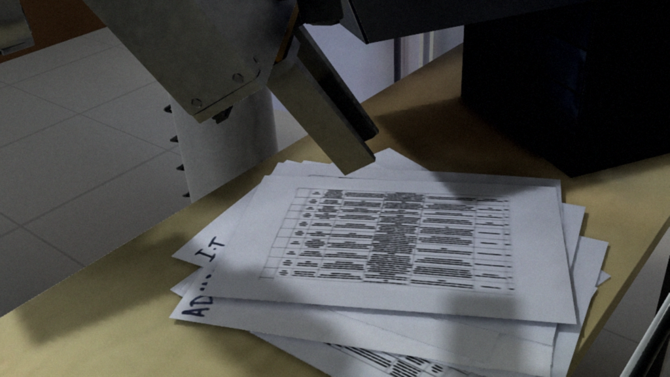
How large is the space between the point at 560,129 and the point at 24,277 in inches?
65.60

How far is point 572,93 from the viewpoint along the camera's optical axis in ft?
2.410

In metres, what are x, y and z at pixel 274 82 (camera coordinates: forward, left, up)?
(0.387, 0.035, 0.061)

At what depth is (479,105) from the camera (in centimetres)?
94.0

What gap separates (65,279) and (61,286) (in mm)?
10

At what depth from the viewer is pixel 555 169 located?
79.7cm

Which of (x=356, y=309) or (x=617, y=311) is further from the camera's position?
(x=617, y=311)

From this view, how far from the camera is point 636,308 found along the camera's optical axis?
1666mm

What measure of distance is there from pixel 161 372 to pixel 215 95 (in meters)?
0.323

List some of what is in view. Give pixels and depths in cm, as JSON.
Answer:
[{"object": "printed sheet", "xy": [296, 241], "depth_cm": 68.1}]

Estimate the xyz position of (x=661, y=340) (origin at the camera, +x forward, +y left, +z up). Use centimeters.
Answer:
(32.8, -15.9, -7.4)

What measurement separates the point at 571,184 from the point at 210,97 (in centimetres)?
55.3

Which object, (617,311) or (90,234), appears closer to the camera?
(617,311)

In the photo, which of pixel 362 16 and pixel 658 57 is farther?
pixel 658 57

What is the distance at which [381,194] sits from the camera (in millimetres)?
746

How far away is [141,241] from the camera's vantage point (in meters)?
0.727

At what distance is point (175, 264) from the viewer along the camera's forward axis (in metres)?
0.689

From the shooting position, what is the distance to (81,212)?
2.214 m
